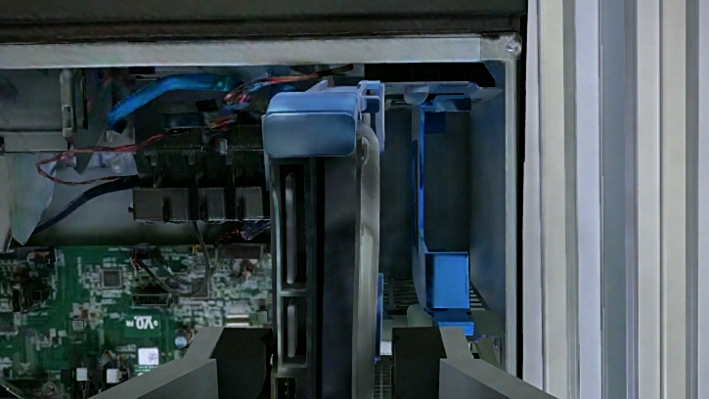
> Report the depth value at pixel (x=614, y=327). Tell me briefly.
The image puts pixel (x=614, y=327) at a depth of 0.461 metres.
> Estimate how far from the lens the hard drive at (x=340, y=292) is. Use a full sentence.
The camera depth at the hard drive at (x=340, y=292) is 0.128 metres.
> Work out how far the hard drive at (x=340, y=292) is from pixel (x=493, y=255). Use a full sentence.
A string stretched from the hard drive at (x=340, y=292) to pixel (x=493, y=255) would measure 0.232 metres.
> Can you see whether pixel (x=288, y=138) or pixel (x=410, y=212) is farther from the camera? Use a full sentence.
Comparing pixel (x=410, y=212) and pixel (x=288, y=138), the more distant object is pixel (x=410, y=212).
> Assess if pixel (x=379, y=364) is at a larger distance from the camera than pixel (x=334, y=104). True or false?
True.
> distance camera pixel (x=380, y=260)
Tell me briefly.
The distance from the camera to pixel (x=380, y=260) is 0.451 metres.
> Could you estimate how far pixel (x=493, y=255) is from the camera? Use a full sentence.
From the viewpoint of this photo, pixel (x=493, y=255) is 0.348 metres away.
